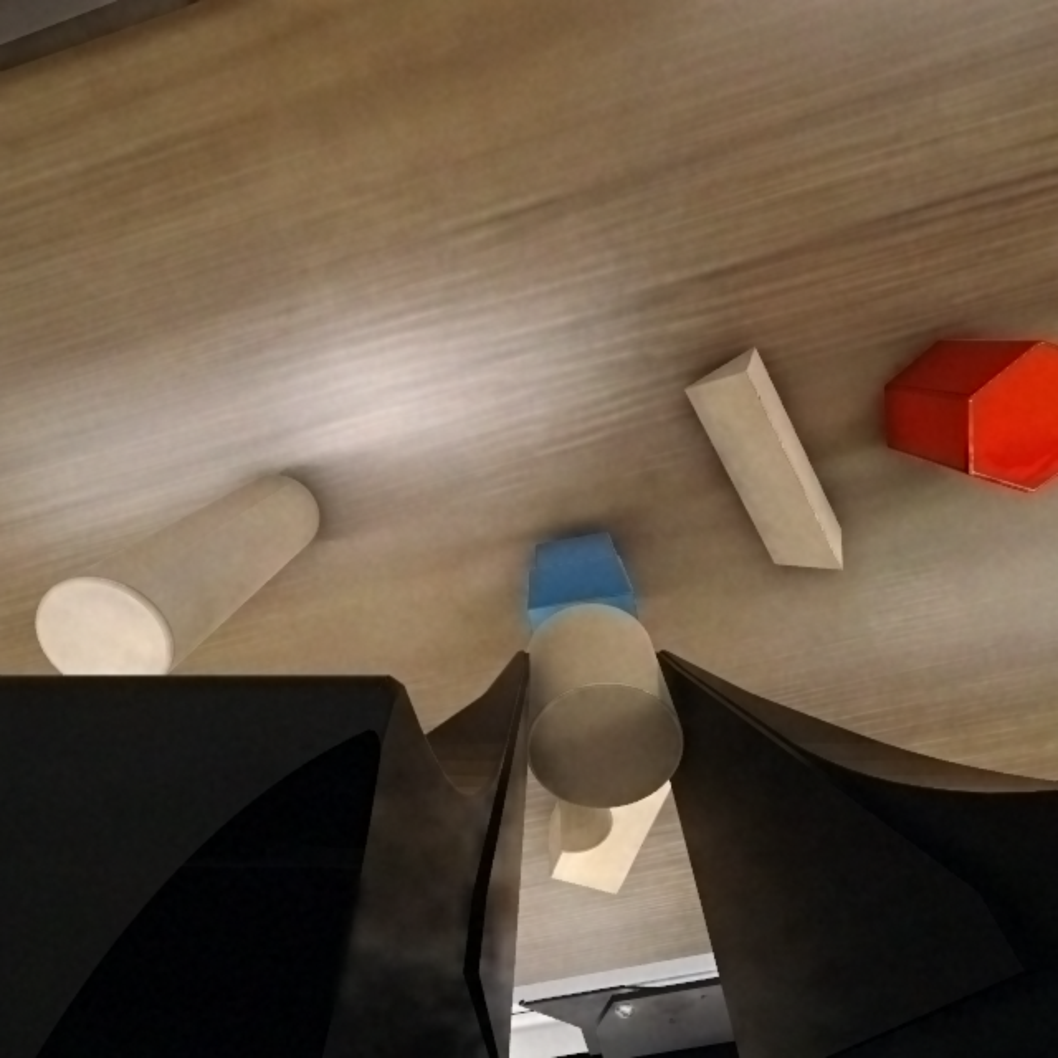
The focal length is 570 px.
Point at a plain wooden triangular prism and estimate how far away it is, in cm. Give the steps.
Pixel: (789, 490)
Opposite edges: (719, 367), (819, 568)
Size in pixels = √((819 - 719)² + (568 - 367)²) = 225 px
Actual size ≈ 7.8 cm
Distance from the camera = focal length × actual size / size in pixels = 570 × 7.8 / 225 = 19.8 cm
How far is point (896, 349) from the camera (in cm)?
18.9
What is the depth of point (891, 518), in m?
0.208
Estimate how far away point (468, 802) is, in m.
0.036
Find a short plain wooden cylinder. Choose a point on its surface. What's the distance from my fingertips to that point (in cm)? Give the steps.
Where the fingertips would meet: at (586, 664), depth ≈ 13.1 cm
Short plain wooden cylinder: at (594, 710), depth ≈ 10.2 cm
Ahead = object depth - fingertip depth = 10.2 - 13.1 = -2.9 cm
Right of the fingertips ≈ -0.1 cm
Down from the fingertips ≈ 0.2 cm
Straight-line distance = √(ahead² + right² + down²) = √((-2.9)² + (-0.1)² + 0.2²) = 2.9 cm
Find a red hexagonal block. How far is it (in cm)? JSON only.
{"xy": [992, 417], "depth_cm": 15.6}
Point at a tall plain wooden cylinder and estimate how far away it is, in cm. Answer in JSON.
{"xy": [157, 619], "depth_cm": 12.1}
